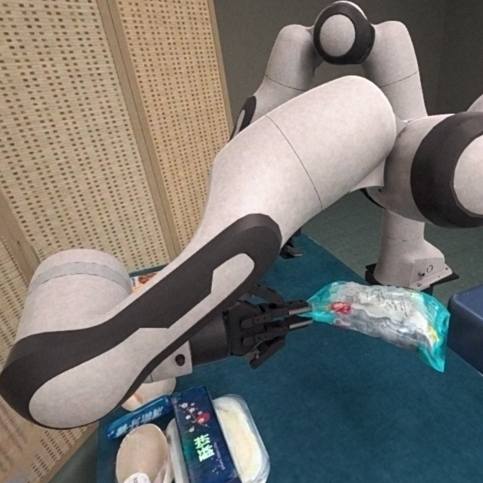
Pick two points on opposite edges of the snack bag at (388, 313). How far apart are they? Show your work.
Actual size: about 20.3 cm
Endpoints: (322, 288), (447, 337)
Apparent size = sqrt((447 - 322)^2 + (337 - 288)^2) = 134 px
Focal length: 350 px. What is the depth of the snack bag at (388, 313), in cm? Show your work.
Distance = focal length * actual size / apparent size = 350 * 20.3 / 134 = 53.0 cm
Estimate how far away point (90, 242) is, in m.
1.28
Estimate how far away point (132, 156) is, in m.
1.29
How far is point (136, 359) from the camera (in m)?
0.29
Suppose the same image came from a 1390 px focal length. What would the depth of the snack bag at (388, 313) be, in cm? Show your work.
Distance = focal length * actual size / apparent size = 1390 * 20.3 / 134 = 210.6 cm
